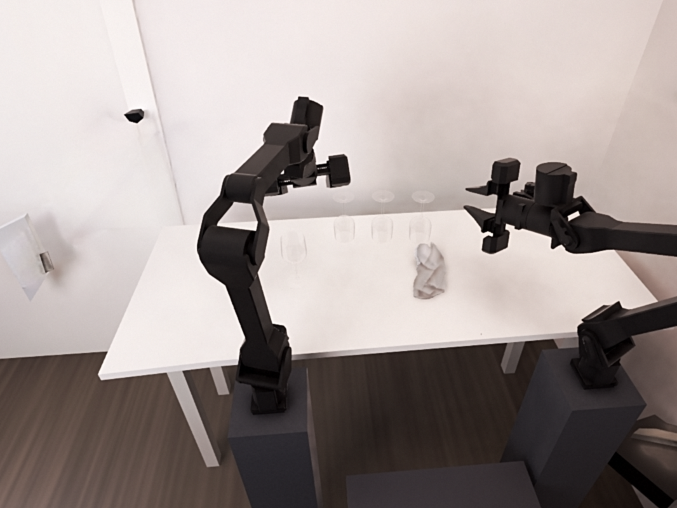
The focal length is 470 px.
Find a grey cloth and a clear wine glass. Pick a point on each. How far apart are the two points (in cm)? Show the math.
Grey cloth: at (433, 279), depth: about 111.3 cm
Clear wine glass: at (343, 234), depth: about 122.2 cm
Gap across the image: about 24.0 cm
Depth gap = 122.2 - 111.3 = 10.9 cm
Distance = sqrt(gap across the image^2 + depth gap^2) = sqrt(24.0^2 + 10.9^2) = 26.4 cm
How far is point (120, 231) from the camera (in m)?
1.537
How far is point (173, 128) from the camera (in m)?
1.333
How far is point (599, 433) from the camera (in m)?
0.912
